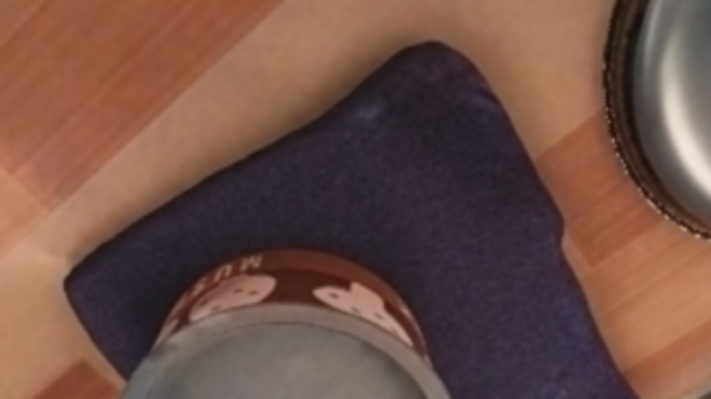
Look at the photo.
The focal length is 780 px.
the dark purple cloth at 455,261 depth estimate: 0.17 metres
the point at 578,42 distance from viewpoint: 0.16 metres
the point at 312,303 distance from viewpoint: 0.14 metres
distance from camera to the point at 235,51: 0.16 metres
